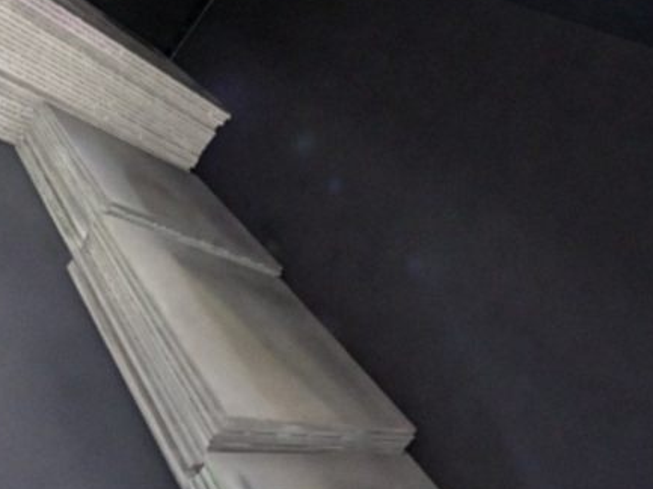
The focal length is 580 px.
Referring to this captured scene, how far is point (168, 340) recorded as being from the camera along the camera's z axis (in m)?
0.270

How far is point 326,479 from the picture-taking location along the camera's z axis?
0.289 meters

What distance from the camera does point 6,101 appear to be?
0.408 meters

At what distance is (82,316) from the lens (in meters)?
0.299

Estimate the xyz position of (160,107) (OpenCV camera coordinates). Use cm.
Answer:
(-15.8, -12.8, 50.6)

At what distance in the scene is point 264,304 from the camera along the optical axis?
39.6 centimetres

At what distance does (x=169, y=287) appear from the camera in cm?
30.6

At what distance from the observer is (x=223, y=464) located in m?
0.237

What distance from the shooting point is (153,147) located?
0.530 meters

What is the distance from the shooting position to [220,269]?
392 mm
